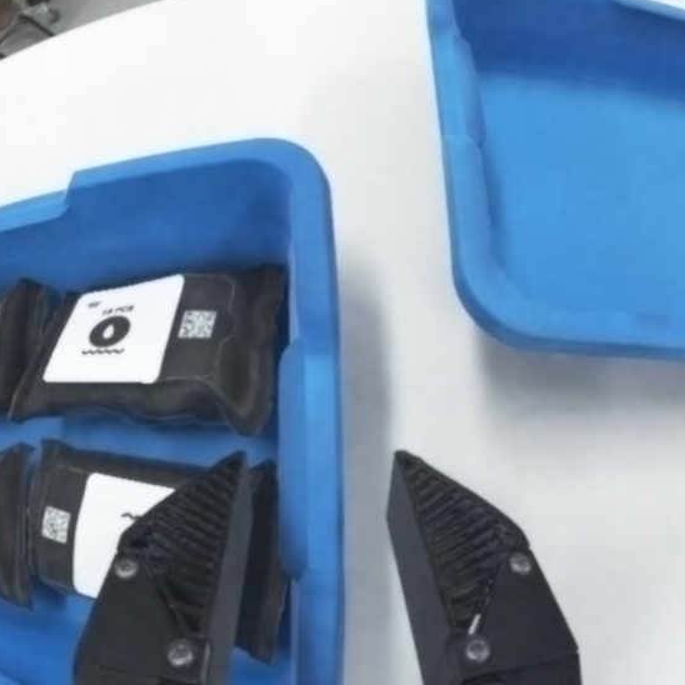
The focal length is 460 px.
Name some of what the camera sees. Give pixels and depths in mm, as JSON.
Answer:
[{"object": "black package", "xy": [193, 348], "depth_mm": 181}, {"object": "blue bin", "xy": [568, 91], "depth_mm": 249}]

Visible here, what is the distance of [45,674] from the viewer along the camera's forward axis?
130mm

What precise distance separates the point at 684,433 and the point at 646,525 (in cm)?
5.0

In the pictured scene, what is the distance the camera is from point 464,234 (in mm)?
138

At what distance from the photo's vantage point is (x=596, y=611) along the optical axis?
0.164 meters

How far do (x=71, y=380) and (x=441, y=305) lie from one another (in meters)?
0.176

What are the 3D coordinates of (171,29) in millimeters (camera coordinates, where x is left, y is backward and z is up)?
(148, -321, 280)

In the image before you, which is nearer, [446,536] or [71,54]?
[446,536]

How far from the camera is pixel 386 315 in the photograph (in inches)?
8.57

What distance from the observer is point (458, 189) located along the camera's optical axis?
14.3 centimetres

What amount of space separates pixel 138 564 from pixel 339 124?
0.256 m

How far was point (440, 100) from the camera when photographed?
6.68 inches

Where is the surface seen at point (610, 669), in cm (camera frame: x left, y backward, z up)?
(-13.0, -15.3, -15.5)

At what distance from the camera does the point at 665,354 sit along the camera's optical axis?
0.124m

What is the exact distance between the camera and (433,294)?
21.9 cm

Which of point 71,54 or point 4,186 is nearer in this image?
point 4,186

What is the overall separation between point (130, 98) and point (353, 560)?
350 millimetres

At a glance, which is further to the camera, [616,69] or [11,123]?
[11,123]
